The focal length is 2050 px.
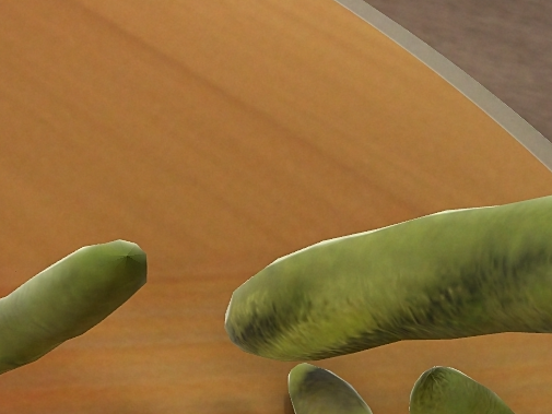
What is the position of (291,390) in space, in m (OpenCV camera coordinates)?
(0.002, 0.029, 0.325)

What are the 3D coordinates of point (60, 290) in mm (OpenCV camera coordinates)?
(-22, 8, 207)

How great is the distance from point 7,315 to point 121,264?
0.119 feet

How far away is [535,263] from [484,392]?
0.079m

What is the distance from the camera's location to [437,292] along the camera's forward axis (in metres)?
0.259

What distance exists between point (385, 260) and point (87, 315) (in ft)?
0.227

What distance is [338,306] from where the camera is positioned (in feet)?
0.935

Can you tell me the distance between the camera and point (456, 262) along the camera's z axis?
0.255 m

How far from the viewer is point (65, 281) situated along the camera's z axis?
0.670 feet

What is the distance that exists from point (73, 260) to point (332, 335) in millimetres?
94

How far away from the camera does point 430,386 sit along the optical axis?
0.301 meters

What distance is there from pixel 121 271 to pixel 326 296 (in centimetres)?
9.2

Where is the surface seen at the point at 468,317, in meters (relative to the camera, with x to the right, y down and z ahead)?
(0.024, 0.014, 0.257)

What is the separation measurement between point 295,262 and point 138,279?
97mm

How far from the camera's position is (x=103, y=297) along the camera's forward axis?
0.203 m

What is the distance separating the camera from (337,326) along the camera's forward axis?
288 mm

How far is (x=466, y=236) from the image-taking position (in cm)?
25.4

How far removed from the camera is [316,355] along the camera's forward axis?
0.303 m
